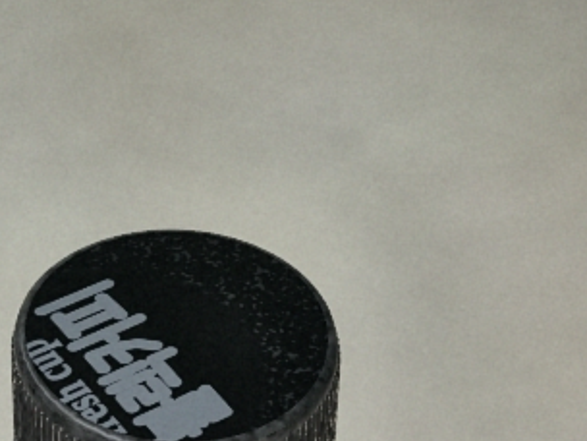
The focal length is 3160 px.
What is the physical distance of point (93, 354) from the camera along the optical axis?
14.60 inches

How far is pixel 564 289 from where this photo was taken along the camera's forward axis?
0.634m

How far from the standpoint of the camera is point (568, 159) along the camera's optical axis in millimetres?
665

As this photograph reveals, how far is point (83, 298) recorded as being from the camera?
0.378 m

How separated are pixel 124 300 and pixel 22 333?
0.044ft

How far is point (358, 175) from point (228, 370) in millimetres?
291

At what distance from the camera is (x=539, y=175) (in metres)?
0.661

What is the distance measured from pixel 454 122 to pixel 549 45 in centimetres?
3.5

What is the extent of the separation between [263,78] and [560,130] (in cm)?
6.5

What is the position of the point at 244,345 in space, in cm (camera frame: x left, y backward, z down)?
(0.6, -37.3, 1.5)

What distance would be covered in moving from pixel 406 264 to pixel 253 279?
0.257 meters

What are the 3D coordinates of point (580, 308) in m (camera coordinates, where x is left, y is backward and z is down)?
(-0.057, -0.629, 0.017)

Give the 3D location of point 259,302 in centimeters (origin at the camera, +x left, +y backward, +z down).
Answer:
(0.4, -37.9, 1.0)

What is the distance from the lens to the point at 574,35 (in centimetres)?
69.7

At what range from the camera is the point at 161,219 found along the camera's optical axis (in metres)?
0.645

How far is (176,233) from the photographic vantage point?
388mm

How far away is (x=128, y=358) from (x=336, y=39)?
0.329 m

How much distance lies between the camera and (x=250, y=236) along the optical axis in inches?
25.28
